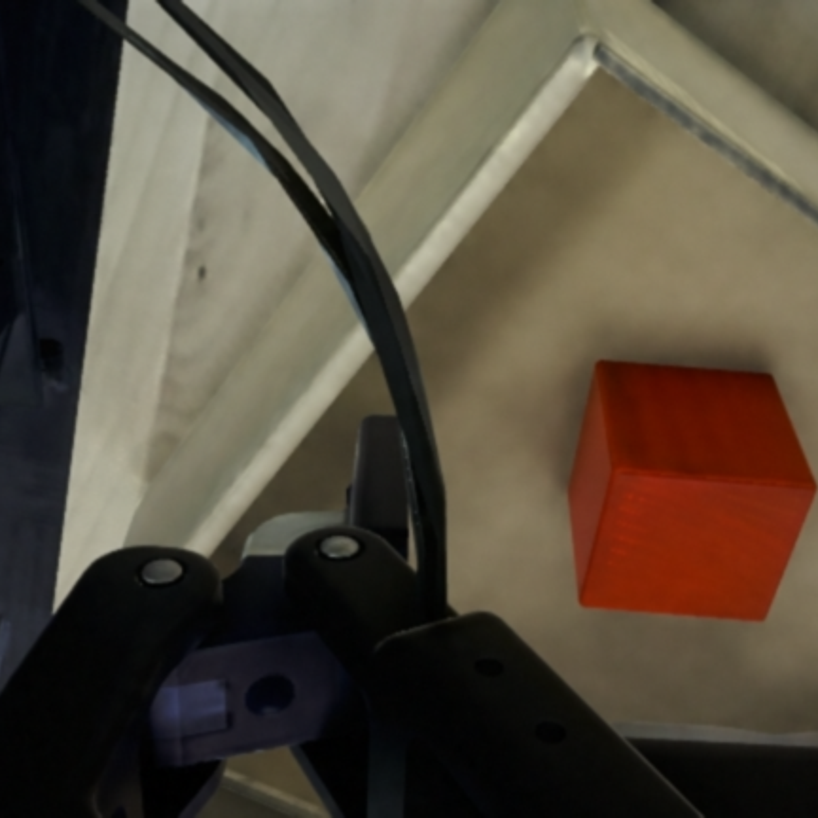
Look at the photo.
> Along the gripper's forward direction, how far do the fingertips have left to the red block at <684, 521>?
Approximately 3.6 in.
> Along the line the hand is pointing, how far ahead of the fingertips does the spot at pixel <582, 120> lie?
Roughly 4.8 in ahead of the tips.
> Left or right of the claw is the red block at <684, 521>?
Going by the photo, right.
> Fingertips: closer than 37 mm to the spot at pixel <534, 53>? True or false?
False
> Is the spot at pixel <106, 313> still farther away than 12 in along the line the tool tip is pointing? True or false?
False
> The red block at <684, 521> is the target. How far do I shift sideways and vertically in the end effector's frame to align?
It's 1.3 in right and 2.4 in down in the gripper's frame.
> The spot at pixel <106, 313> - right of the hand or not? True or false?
False
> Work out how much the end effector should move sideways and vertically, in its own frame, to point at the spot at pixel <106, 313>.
The alignment correction needed for the spot at pixel <106, 313> in gripper coordinates is 5.0 in left and 1.0 in down.
